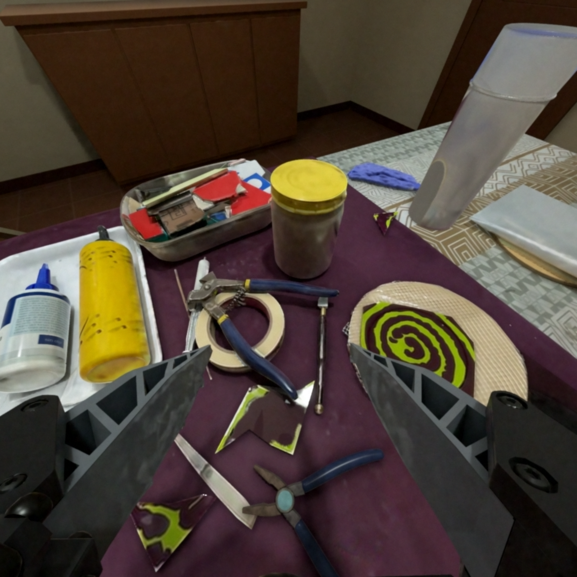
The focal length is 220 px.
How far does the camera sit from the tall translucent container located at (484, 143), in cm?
29.4
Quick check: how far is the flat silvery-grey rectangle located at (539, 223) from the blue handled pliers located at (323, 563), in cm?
59.4
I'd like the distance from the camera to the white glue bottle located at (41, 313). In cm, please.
25.1
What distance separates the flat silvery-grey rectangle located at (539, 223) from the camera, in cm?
40.6
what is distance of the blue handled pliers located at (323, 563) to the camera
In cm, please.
17.3
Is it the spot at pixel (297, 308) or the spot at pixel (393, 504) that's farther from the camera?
spot at pixel (297, 308)
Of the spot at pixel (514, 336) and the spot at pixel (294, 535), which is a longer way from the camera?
spot at pixel (514, 336)
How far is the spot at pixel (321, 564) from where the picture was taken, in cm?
17.2
